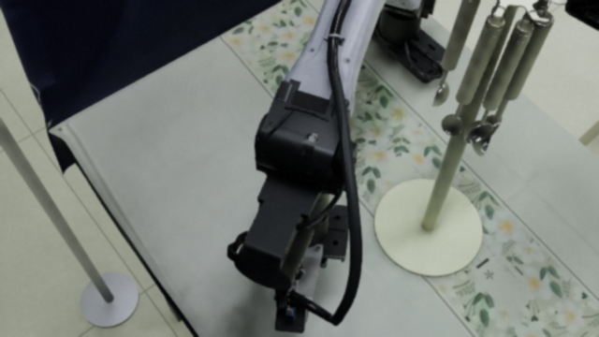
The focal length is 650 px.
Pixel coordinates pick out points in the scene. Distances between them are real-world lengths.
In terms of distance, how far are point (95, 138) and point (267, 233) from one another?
47.1cm

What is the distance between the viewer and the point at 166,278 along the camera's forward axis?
0.824m

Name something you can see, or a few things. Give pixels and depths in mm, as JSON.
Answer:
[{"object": "hanging kitchen utensil", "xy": [493, 91], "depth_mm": 587}]

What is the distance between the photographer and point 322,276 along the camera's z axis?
0.829m

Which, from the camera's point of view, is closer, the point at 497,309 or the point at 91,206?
the point at 497,309

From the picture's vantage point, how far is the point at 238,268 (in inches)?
23.51

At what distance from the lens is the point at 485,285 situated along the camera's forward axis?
826 millimetres

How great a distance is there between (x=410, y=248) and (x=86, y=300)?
100.2 cm

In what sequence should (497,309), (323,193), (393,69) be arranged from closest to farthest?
(323,193), (497,309), (393,69)

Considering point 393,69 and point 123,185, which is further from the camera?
point 393,69

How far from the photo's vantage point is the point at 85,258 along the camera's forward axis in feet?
4.451

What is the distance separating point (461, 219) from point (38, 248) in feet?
3.895

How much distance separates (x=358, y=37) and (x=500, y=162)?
44.1cm

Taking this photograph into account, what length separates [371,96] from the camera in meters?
0.984

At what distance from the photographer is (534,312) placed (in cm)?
80.8

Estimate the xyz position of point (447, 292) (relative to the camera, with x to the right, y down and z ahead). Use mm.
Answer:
(188, 157, 820)

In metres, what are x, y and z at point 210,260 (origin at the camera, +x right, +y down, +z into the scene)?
(-0.116, 0.119, 0.838)

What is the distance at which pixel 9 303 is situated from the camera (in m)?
1.573
